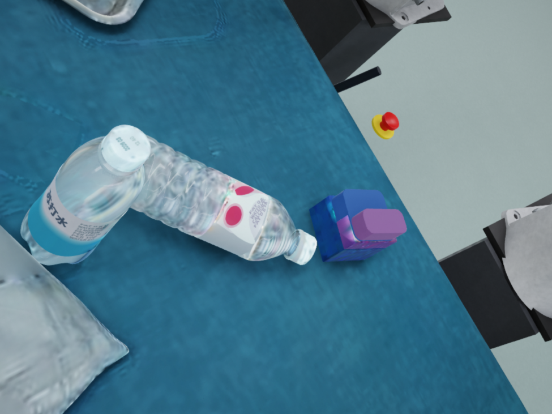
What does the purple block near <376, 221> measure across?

7.2 cm

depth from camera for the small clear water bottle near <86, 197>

44.9 cm

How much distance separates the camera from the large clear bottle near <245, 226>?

60.9 cm

